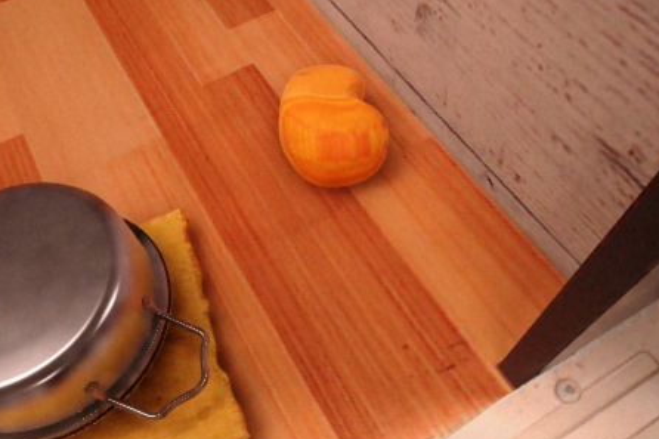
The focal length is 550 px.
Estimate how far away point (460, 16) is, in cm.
20.1
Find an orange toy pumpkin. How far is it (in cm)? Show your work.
Location: (333, 107)
Opposite edges: (301, 70), (357, 183)
Apparent span = sqrt((357 - 301)**2 + (183 - 70)**2) = 126 px
Real span ~ 5.9 cm
Depth = focal length * real span / apparent span = 550 * 5.9 / 126 = 25.8 cm
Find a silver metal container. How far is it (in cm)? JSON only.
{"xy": [65, 354], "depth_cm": 17.2}
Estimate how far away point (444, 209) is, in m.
0.238
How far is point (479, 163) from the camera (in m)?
0.235
